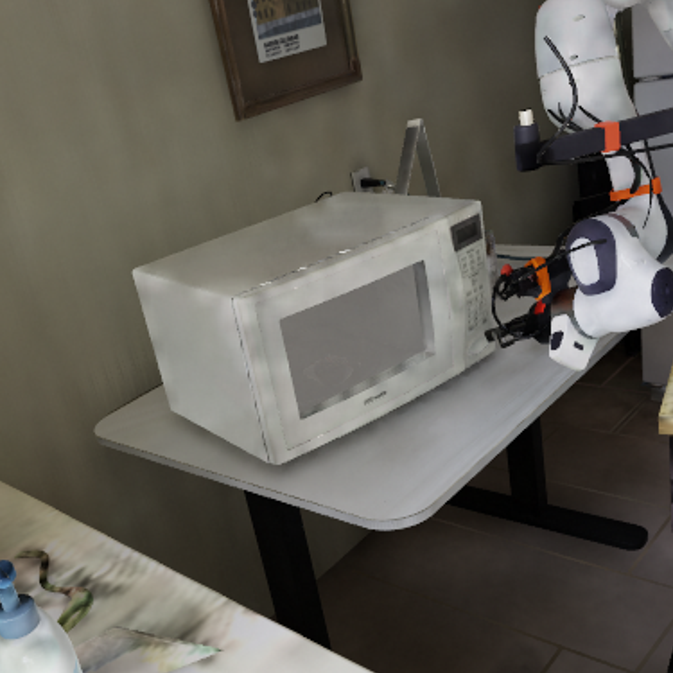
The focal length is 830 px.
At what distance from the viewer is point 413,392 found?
1491mm

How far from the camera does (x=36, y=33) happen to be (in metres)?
1.534

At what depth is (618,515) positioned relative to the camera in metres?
2.351

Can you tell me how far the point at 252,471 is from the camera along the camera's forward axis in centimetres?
138.8

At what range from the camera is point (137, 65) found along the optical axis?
1.708 metres

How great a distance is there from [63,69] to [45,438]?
719 millimetres

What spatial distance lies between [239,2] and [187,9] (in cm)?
14.7

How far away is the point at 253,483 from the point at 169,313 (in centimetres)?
34.5

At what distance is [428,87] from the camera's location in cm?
250.2

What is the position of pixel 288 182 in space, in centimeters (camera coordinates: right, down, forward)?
(-12.5, -37.5, 207.8)

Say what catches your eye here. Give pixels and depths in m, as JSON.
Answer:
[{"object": "soap bottle", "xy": [26, 646], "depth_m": 0.542}, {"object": "white folding desk lamp", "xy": [411, 139], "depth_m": 2.058}, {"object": "white microwave", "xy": [359, 311], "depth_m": 1.378}]

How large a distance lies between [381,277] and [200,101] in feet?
2.353

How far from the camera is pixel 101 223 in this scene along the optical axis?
1.673m

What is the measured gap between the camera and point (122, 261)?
5.646ft

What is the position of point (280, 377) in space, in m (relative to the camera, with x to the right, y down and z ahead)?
(-0.091, 0.067, 1.318)
